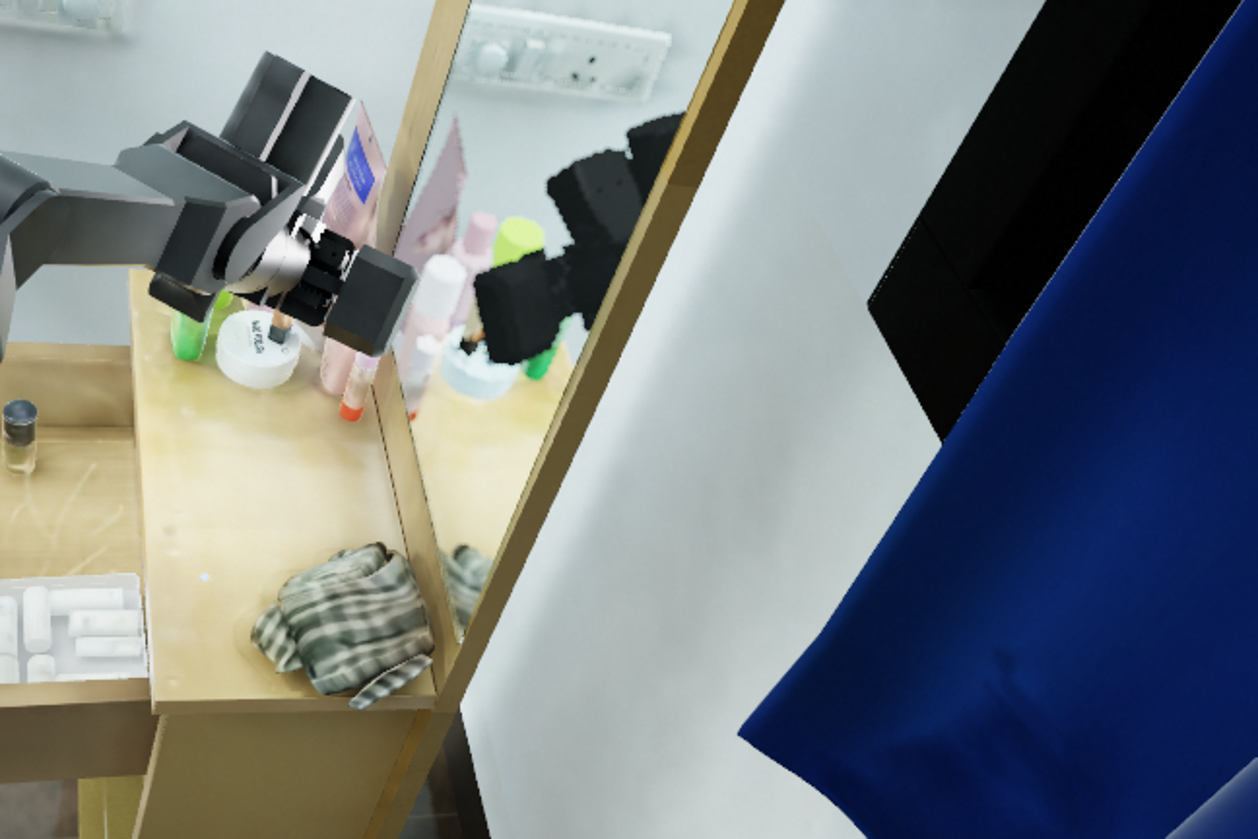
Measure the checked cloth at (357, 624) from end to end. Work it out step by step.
Real size ~ 10.3 cm
Edge pixels: (276, 673), (419, 588)
Apparent size = sqrt((419 - 276)**2 + (673 - 588)**2) = 166 px
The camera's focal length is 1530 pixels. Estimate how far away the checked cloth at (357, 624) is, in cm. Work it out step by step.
Depth = focal length * real size / apparent size = 1530 * 10.3 / 166 = 94.9 cm
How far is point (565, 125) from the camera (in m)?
0.784
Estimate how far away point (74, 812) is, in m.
1.494
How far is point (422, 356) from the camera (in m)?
1.002
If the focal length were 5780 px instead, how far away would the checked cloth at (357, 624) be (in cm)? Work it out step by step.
Depth = focal length * real size / apparent size = 5780 * 10.3 / 166 = 358.6 cm
